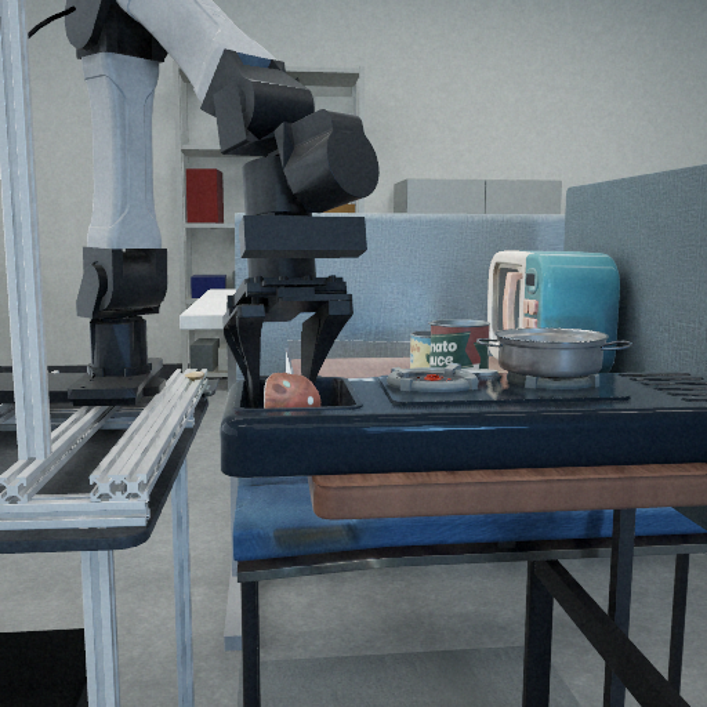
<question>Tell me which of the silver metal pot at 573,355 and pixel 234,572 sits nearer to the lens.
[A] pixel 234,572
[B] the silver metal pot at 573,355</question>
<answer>[B] the silver metal pot at 573,355</answer>
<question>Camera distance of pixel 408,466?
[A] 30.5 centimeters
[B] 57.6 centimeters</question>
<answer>[B] 57.6 centimeters</answer>
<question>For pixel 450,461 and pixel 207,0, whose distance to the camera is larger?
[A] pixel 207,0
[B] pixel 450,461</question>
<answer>[A] pixel 207,0</answer>
